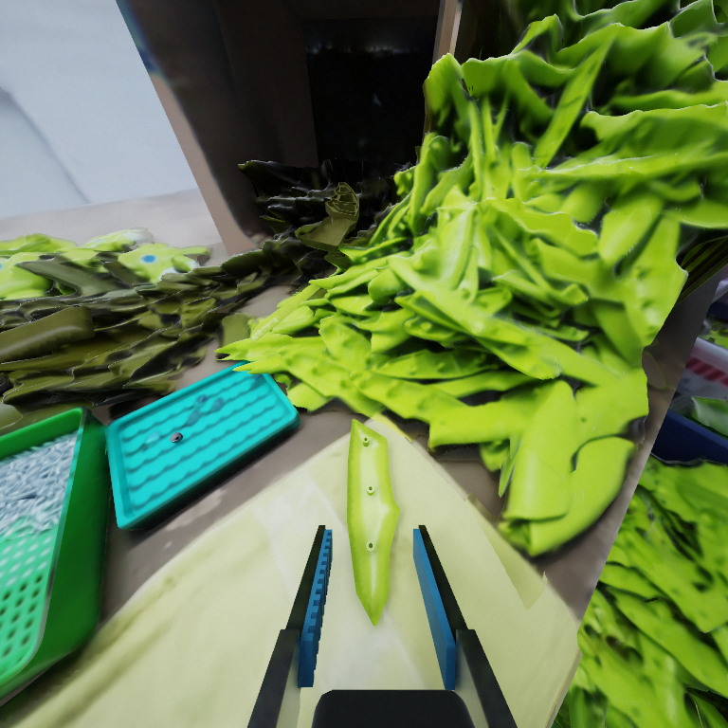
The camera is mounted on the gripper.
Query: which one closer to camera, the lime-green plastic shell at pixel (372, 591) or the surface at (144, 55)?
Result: lime-green plastic shell at pixel (372, 591)
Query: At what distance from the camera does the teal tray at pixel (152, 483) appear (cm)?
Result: 16.7
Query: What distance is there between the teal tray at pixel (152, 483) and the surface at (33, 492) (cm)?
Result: 7.7
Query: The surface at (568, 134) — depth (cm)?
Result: 24.4
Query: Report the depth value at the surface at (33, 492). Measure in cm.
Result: 16.1
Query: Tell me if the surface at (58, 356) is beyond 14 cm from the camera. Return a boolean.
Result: True
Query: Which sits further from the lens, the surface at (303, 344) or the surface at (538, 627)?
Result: surface at (303, 344)
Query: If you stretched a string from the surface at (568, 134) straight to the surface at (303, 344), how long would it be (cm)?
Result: 36.0
